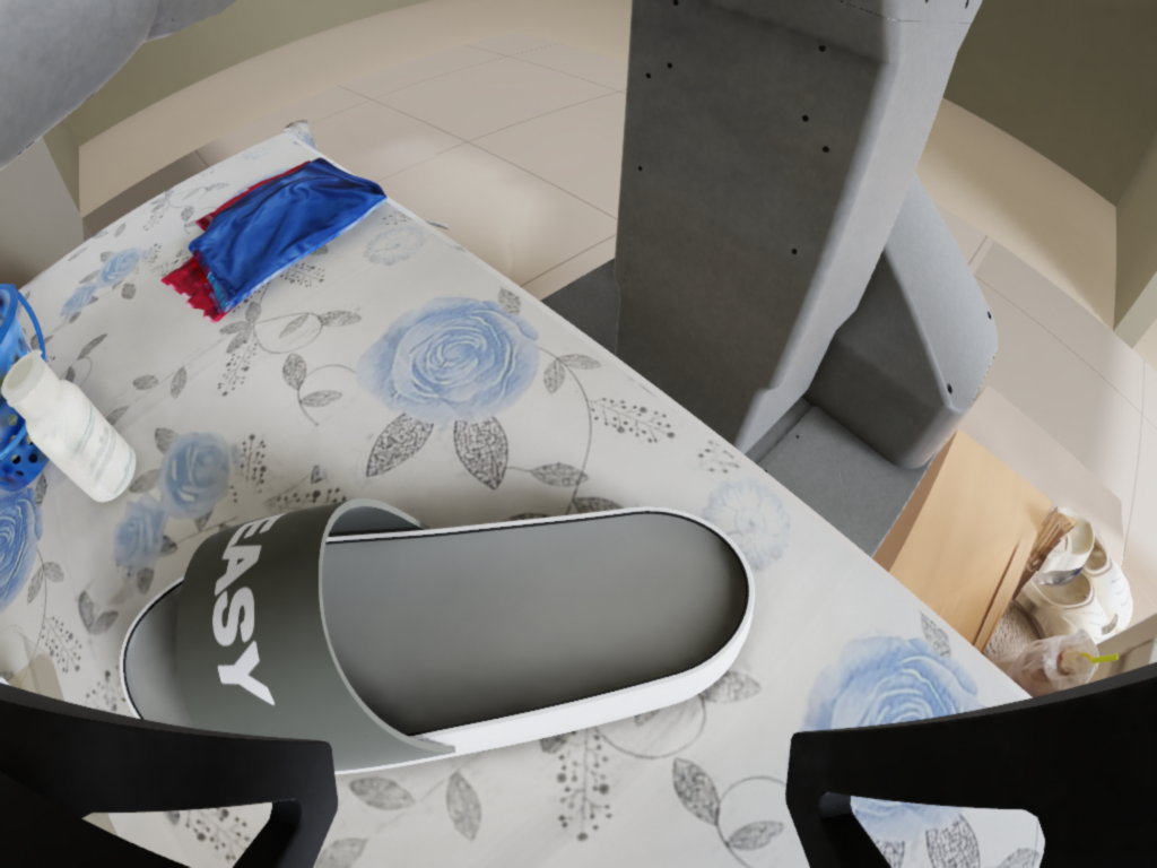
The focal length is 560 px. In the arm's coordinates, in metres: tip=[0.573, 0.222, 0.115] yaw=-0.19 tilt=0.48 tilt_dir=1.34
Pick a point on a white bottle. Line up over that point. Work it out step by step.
White bottle: pixel (88, 461)
Where the gripper would land: (563, 785)
Gap right in the picture ≈ -0.274 m
Gap up in the picture ≈ 0.127 m
Picture right, in the arm's axes = (cos(yaw), sin(yaw)) = (cos(-0.19), sin(-0.19)) = (0.982, -0.189)
Picture up, in the arm's axes = (-sin(yaw), cos(yaw)) = (0.189, 0.982)
Move = gap right × picture right + gap up × picture up = -0.274 × (0.982, -0.189) + 0.127 × (0.189, 0.982) = (-0.245, 0.177) m
Goal = tip + move = (0.573, 0.222) + (-0.245, 0.177) = (0.328, 0.399) m
Length of the move = √((-0.245)² + 0.177²) = 0.302 m
Already lined up (within 0.02 m)? 0.302 ≥ 0.02, so no
